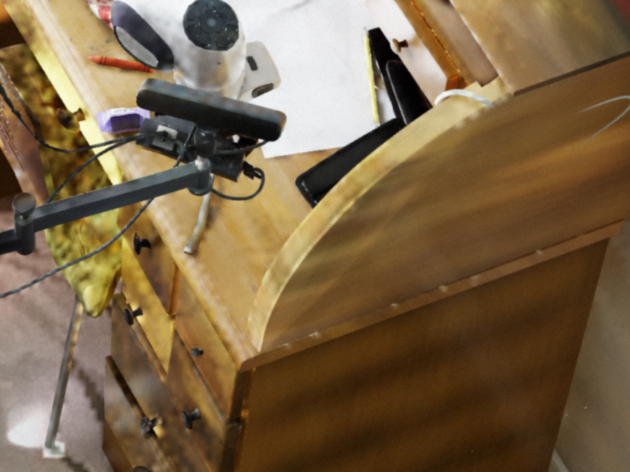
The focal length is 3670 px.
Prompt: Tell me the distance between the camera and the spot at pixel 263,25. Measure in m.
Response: about 4.98 metres

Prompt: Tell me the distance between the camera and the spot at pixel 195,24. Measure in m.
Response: about 4.43 metres

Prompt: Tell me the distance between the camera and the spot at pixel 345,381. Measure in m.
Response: about 4.86 metres

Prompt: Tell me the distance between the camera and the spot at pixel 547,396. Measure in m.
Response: about 5.17 metres

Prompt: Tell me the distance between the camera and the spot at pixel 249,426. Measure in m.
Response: about 4.83 metres

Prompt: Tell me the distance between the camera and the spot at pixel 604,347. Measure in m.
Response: about 5.15 metres

